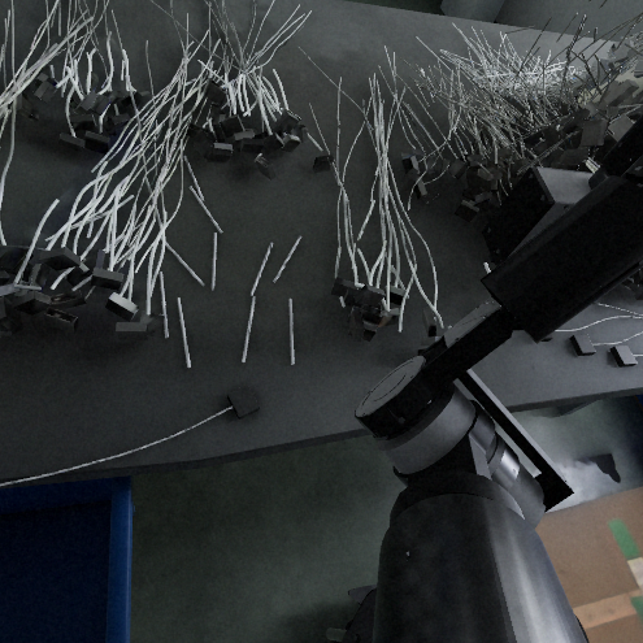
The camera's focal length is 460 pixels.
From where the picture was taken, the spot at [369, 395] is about 0.40 m away.
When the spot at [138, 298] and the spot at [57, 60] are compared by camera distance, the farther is the spot at [57, 60].
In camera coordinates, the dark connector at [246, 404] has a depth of 0.49 m.
